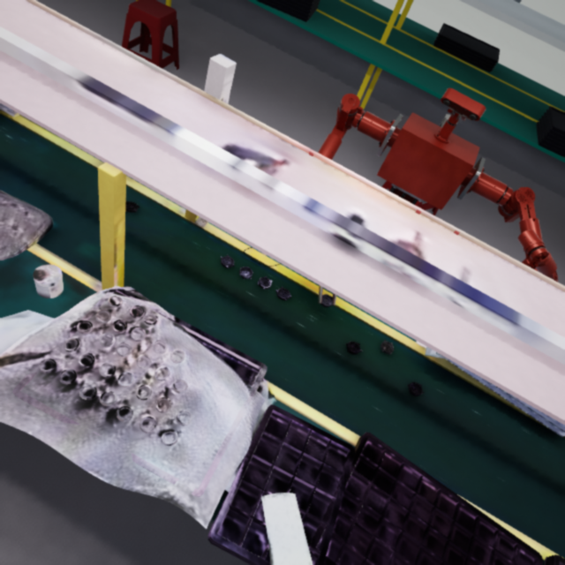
**Please identify which of the rectangular block at 222,74 and the surface at 354,320 is nearest the camera.**
rectangular block at 222,74

**How far does the camera sit from the surface at 178,561? Measure in m. Digits only.**
1.66

**Please determine how far apart the rectangular block at 222,74 and the surface at 354,320 are. Measure in m. Digits only.**
0.93

**Say the depth of the surface at 353,477. Measure in m. Digits only.**
1.24

**How far off is the surface at 394,154 from whoever took this picture? Measure in m. Digits only.**
1.78

**Based on this photo, what's the distance between the surface at 394,154 and the surface at 353,477? Measure in m. Digits only.**
1.20

**The surface at 11,471 — depth? Measure in m. Digits only.**
1.69

**which one closer to camera, the surface at 56,503 or the surface at 352,438?**
surface at 352,438

